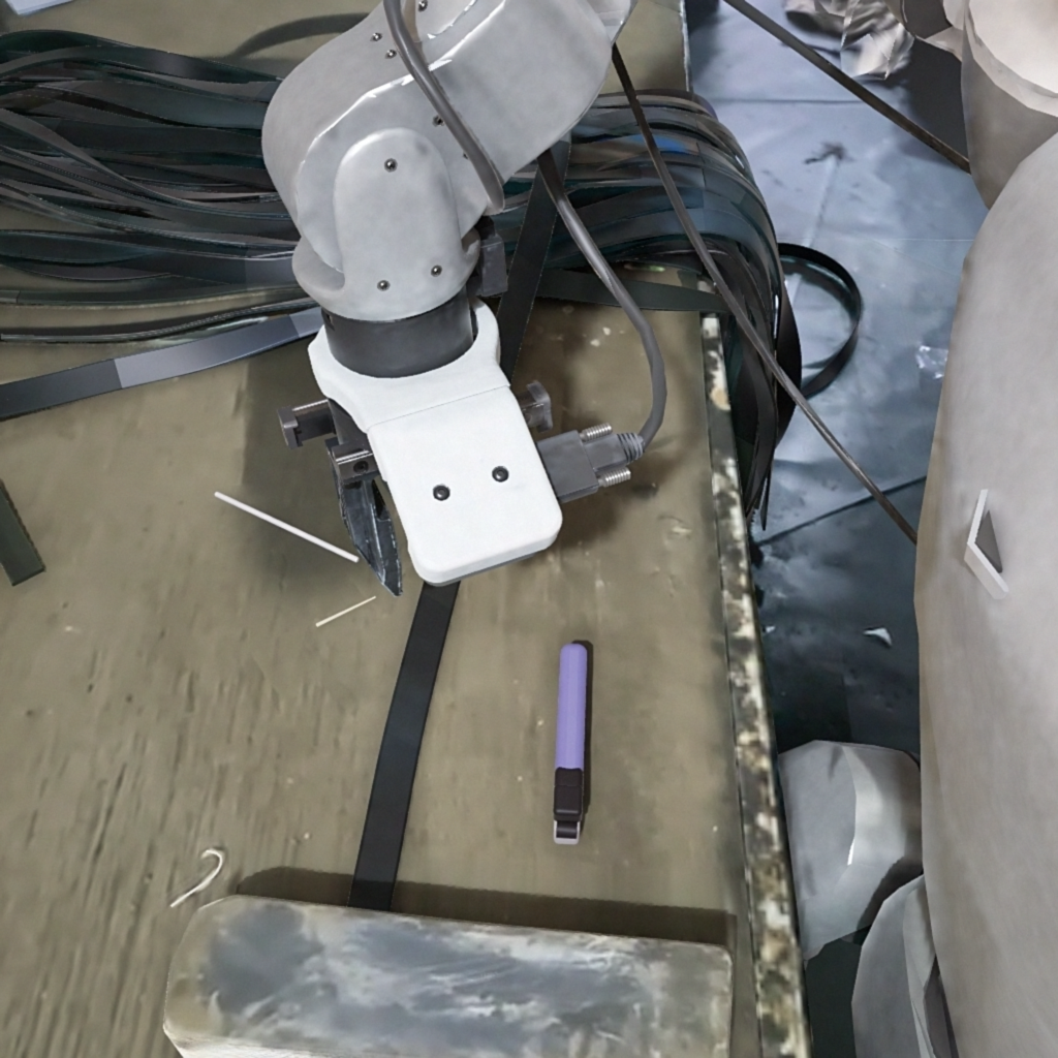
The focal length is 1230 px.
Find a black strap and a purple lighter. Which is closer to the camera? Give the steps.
Black strap: at (429, 623), depth ≈ 54.1 cm
Purple lighter: at (562, 818), depth ≈ 46.8 cm
Comparison: 46.8 < 54.1
Closer to the camera: purple lighter
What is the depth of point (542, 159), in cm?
42.1
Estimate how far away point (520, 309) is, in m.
0.635
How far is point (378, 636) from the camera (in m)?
0.541
